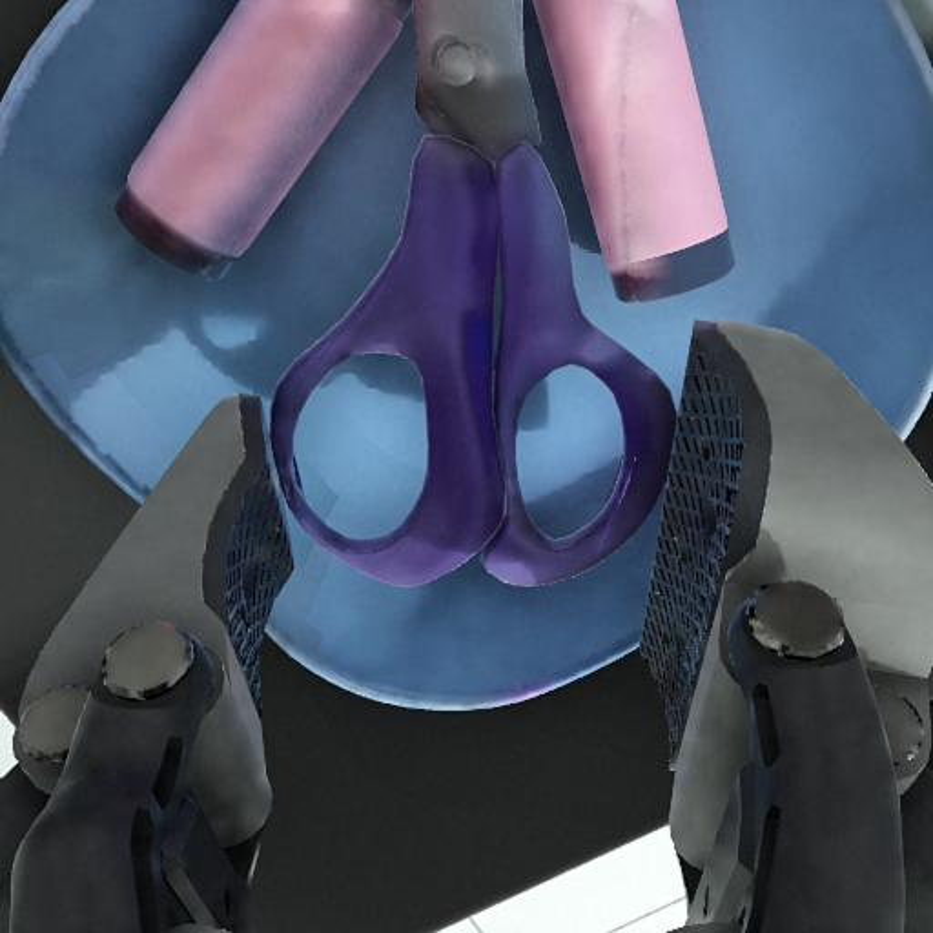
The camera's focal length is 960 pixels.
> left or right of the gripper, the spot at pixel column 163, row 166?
Left, that's it.
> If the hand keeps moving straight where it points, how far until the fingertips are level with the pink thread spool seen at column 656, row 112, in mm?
23 millimetres.
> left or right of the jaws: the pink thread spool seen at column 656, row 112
I'd say right.
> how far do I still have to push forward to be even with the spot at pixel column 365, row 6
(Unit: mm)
About 30 millimetres along the axis.
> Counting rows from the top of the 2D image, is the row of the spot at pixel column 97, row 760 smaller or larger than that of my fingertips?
The row number is larger for the spot at pixel column 97, row 760.
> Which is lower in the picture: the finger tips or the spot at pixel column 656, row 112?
The finger tips are lower in the picture.
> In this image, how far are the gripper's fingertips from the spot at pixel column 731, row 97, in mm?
The fingertips are 61 millimetres from the spot at pixel column 731, row 97.
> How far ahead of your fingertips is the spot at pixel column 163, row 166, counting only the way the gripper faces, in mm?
21 millimetres.
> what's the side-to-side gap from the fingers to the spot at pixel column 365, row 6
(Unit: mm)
Estimate: 14 millimetres to the left.
